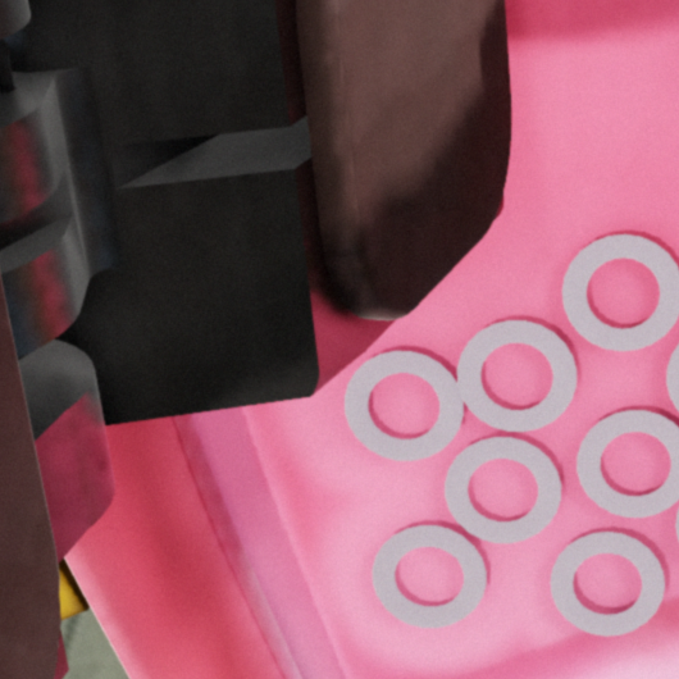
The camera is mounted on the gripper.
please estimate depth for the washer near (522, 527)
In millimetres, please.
197 mm
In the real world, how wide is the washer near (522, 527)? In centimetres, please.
1.3 cm
